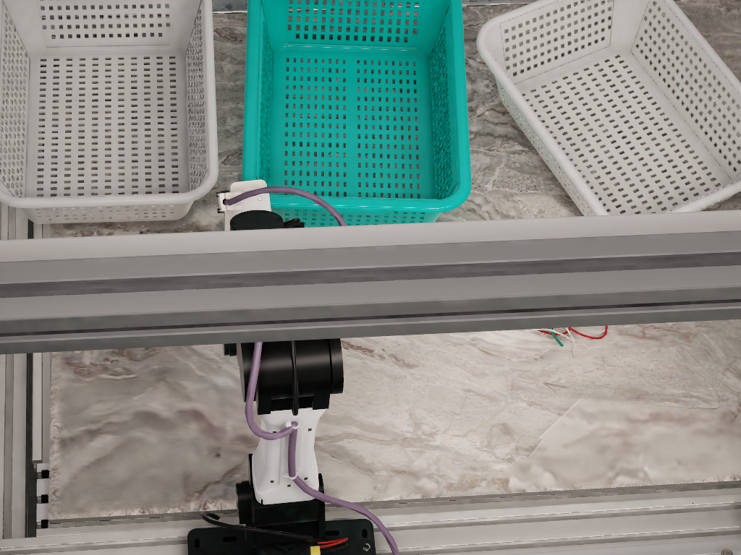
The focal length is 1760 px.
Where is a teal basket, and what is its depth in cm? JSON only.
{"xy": [428, 56], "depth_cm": 227.1}
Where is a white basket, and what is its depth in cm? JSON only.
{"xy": [28, 38], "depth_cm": 221.8}
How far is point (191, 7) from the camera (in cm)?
220.7
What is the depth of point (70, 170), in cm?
215.0
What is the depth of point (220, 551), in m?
1.88
